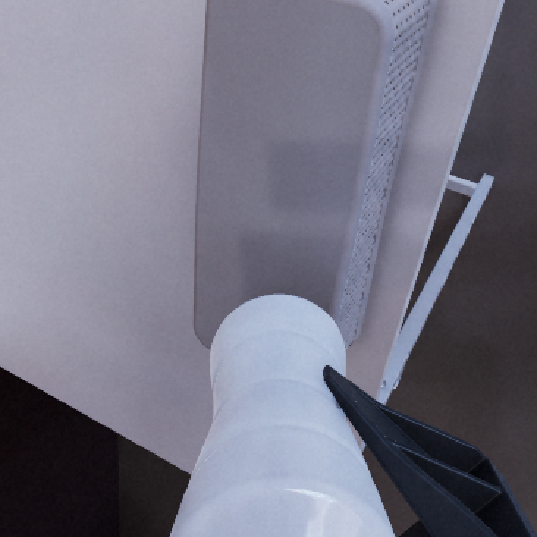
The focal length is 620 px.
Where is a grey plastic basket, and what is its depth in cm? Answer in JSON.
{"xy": [282, 60], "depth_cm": 28.1}
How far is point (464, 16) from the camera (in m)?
0.30
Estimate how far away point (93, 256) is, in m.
0.50
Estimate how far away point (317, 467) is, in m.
0.17
